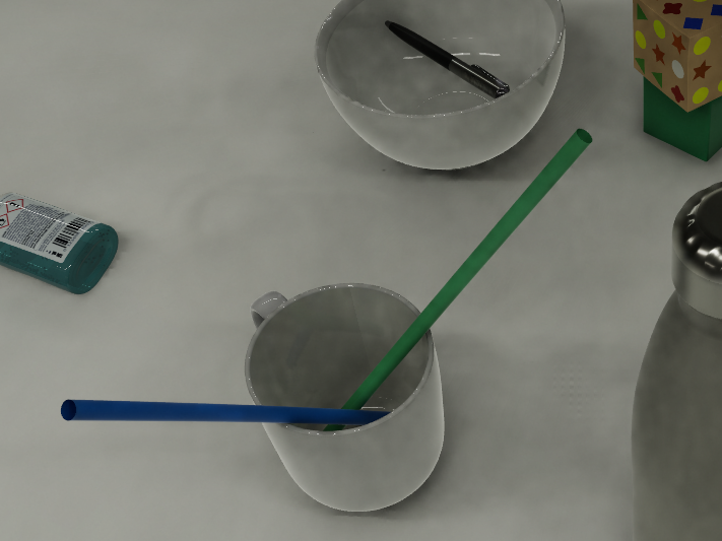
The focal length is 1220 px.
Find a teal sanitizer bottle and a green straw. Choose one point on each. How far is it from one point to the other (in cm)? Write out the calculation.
Teal sanitizer bottle: at (25, 244), depth ≈ 75.8 cm
Green straw: at (581, 137), depth ≈ 49.2 cm
Offset in the image plane ≈ 30.6 cm
Depth offset = 75.8 - 49.2 = 26.6 cm
Total distance = √(offset in the image plane² + depth offset²) = √(30.6² + 26.6²) = 40.5 cm
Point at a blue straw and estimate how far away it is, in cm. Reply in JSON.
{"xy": [239, 414], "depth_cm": 52.4}
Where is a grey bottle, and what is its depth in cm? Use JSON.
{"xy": [704, 483], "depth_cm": 46.0}
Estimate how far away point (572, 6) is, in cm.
86.0
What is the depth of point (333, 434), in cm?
55.4
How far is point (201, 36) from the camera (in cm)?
90.6
